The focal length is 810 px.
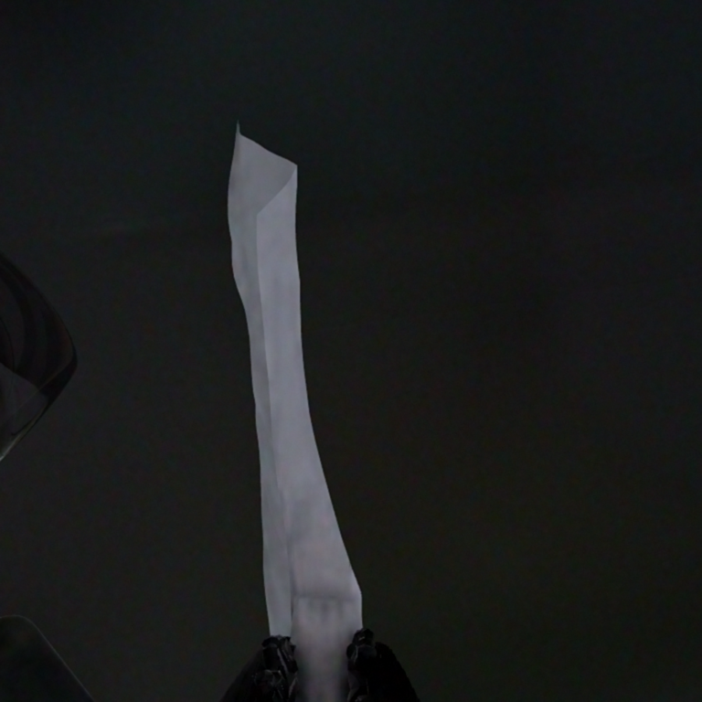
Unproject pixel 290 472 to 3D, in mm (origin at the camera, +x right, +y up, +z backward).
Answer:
(-7, -14, -94)

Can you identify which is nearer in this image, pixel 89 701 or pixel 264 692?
pixel 264 692

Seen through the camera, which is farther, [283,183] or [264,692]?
[283,183]

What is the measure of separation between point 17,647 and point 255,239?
0.155 metres

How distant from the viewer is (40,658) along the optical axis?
23.9 centimetres

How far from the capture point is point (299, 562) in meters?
0.094

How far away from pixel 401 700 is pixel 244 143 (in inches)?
4.12

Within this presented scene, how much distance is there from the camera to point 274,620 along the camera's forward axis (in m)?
0.161

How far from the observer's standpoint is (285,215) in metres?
0.104

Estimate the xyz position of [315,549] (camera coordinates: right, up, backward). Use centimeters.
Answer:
(-0.4, -2.3, -9.4)

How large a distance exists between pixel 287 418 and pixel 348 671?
28 millimetres

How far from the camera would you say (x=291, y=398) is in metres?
0.095

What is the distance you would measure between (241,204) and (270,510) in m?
0.061

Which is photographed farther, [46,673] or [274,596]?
[46,673]

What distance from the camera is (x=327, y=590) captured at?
94 millimetres

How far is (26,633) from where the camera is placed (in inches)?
9.42

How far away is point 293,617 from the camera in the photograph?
0.093 meters
